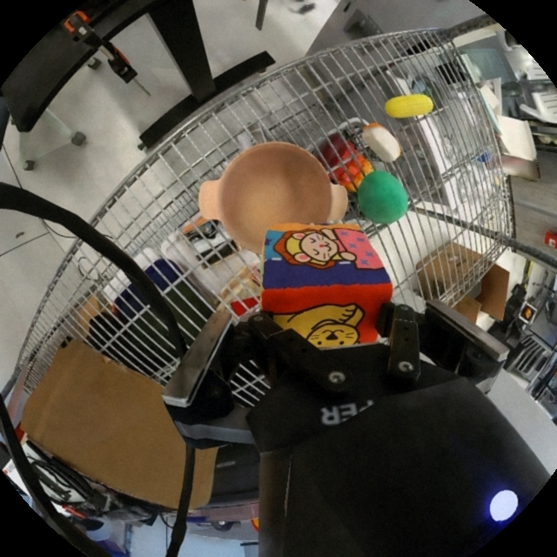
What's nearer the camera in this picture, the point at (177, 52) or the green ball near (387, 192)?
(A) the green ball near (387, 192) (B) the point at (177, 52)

A

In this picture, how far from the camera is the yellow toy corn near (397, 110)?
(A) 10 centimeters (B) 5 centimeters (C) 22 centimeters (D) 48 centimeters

C

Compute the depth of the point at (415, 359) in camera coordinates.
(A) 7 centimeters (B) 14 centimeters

A

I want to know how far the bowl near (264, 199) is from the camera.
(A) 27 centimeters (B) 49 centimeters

A

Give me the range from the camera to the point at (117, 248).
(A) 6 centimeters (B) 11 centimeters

A

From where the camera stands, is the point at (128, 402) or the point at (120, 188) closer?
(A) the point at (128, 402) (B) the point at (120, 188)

B

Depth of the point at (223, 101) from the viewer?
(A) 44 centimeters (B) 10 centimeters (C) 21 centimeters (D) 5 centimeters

C

